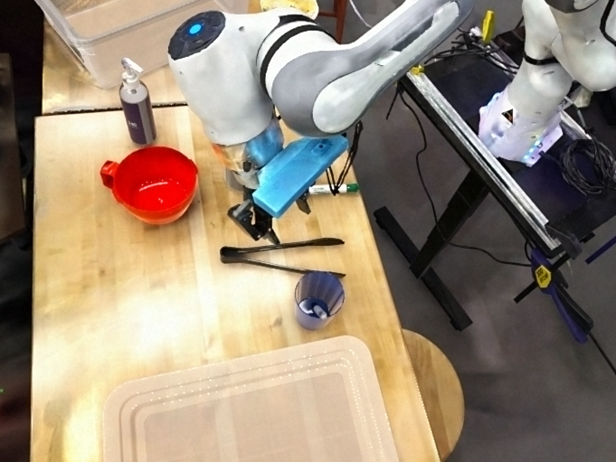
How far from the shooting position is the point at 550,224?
112.8 cm

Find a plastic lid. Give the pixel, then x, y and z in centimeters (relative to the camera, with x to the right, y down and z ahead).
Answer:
[204, 431], at (-15.4, 30.3, 89.7)

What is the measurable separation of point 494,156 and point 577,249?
0.289 meters

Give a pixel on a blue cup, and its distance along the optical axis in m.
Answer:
[321,294], 1.005 m

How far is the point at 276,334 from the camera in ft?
3.234

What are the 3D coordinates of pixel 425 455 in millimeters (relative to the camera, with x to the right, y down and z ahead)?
(191, 362, 920)

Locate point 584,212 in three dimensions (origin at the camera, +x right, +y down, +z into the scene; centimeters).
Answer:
(63.9, -4.0, 123.9)

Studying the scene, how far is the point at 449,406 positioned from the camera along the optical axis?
1277 millimetres

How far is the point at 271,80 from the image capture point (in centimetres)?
59.4

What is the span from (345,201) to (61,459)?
0.627m

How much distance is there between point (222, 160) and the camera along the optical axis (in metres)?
0.703

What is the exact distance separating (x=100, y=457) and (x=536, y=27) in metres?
1.023

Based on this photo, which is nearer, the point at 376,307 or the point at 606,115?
the point at 376,307

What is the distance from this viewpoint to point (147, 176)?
108.4 centimetres

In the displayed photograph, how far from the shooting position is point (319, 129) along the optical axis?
58.2cm

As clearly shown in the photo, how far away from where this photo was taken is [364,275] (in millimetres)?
1054

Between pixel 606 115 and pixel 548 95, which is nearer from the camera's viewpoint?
pixel 548 95

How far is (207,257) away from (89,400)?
286 millimetres

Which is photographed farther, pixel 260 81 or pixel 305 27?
pixel 260 81

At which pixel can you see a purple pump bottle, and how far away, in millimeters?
(137, 89), 998 millimeters
